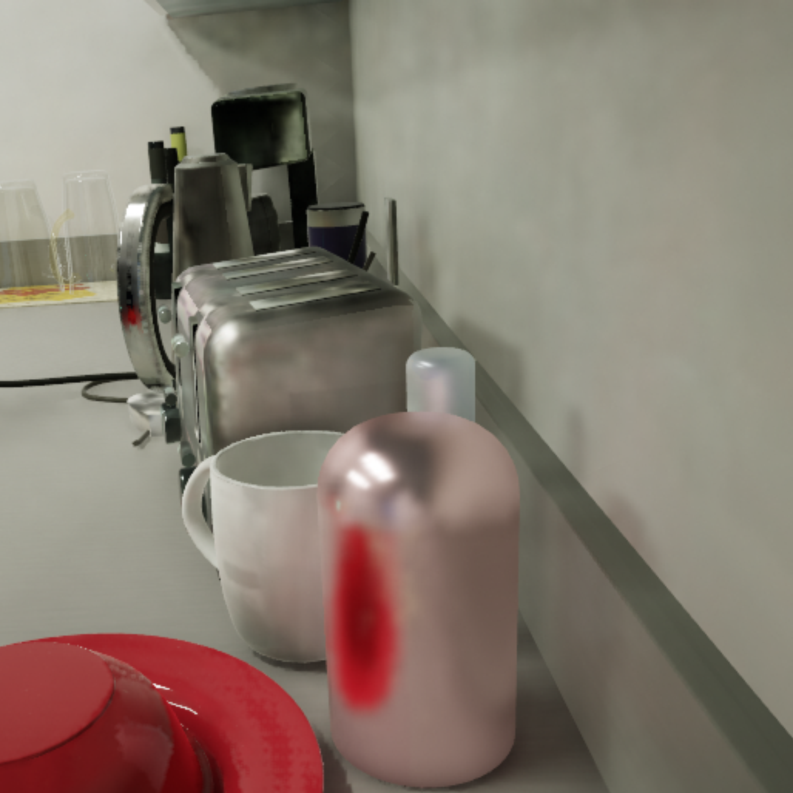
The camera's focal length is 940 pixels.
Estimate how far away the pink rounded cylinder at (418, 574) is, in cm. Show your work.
Physical size ≈ 16.8 cm
Edges: (418, 412), (418, 786)
Size in pixels = 786 − 412 = 374 px
Depth = focal length × physical size / size in pixels = 940 × 16.8 / 374 = 42.2 cm
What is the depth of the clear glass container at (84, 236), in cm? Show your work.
Physical size ≈ 22.4 cm
Edges: (84, 171), (84, 295)
Size in pixels = 295 − 171 = 124 px
Depth = focal length × physical size / size in pixels = 940 × 22.4 / 124 = 169.8 cm
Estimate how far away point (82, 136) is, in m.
1.851
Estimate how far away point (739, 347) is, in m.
0.311
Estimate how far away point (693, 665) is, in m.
0.333
